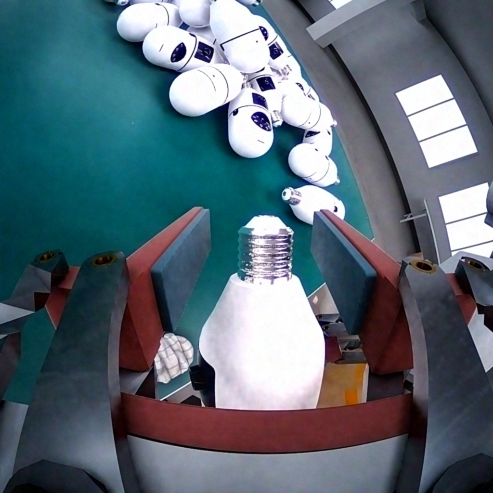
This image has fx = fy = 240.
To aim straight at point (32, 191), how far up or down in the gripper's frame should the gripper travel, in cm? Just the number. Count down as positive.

-2

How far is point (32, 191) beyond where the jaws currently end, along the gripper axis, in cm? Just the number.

5

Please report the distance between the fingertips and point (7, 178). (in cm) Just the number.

23

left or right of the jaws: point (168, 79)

left

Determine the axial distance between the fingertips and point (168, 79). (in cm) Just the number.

25

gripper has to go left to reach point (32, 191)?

Yes.

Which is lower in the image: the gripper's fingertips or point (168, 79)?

The gripper's fingertips.

